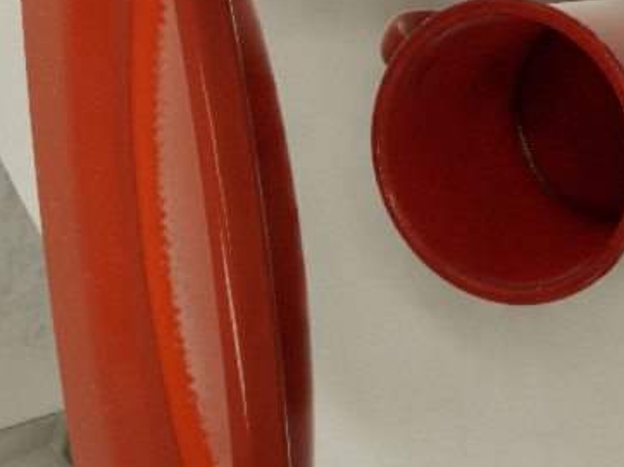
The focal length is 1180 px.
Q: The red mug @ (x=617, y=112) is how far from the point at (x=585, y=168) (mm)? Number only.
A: 24
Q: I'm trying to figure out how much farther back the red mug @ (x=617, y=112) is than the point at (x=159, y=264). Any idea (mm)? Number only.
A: 122
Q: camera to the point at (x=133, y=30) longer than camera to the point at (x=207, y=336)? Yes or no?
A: yes
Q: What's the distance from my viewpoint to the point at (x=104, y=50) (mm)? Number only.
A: 323
